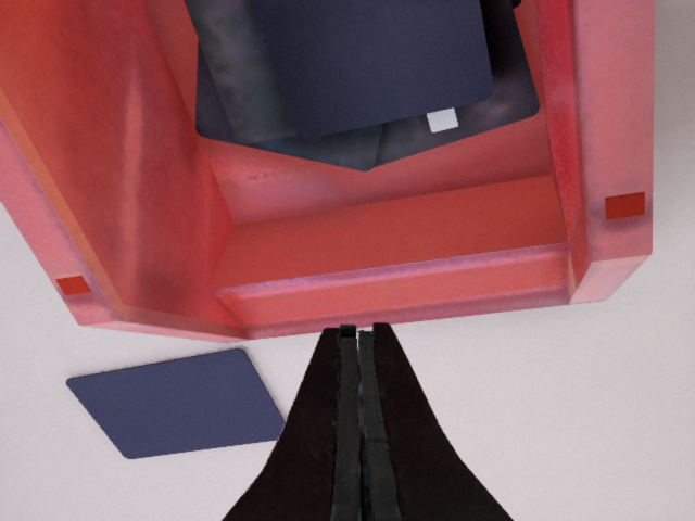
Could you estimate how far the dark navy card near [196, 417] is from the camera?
Roughly 28.3 cm
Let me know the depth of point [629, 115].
Roughly 10.7 cm
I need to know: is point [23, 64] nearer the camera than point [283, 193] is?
Yes
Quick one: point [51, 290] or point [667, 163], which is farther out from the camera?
Point [51, 290]
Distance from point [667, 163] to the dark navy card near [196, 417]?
Roughly 20.7 cm
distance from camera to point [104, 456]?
Roughly 31.2 cm
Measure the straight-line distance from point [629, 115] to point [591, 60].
Roughly 1.2 cm
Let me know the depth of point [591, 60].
Roughly 10.3 cm
